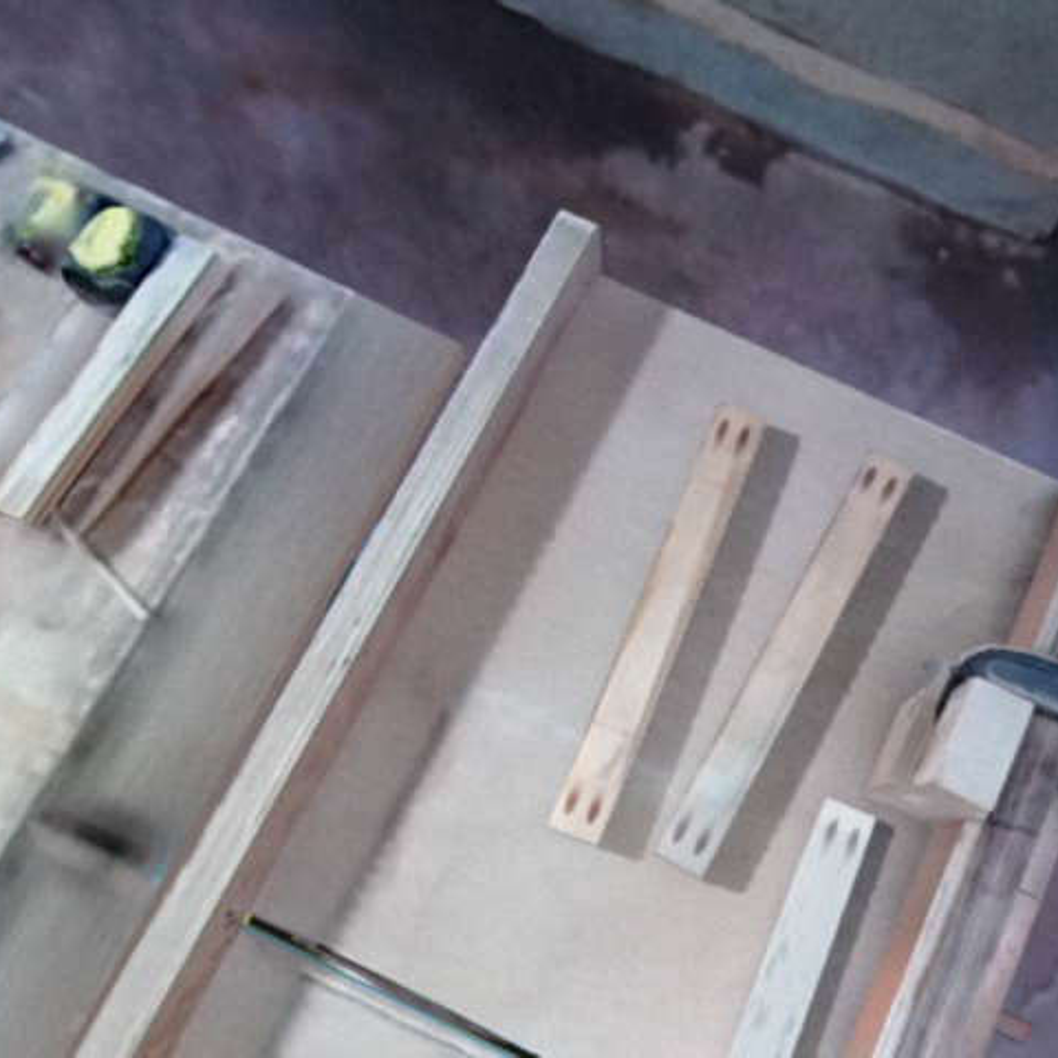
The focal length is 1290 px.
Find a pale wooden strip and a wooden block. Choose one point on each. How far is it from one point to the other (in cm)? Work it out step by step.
Pale wooden strip: at (825, 895), depth ≈ 102.2 cm
Wooden block: at (957, 752), depth ≈ 90.2 cm
Offset across the image ≈ 15.6 cm
Depth offset = 102.2 - 90.2 = 12.0 cm
Distance = √(offset across the image² + depth offset²) = √(15.6² + 12.0²) = 19.7 cm
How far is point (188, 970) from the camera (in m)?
0.933
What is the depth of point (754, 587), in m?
1.115
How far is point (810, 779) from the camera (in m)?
1.069
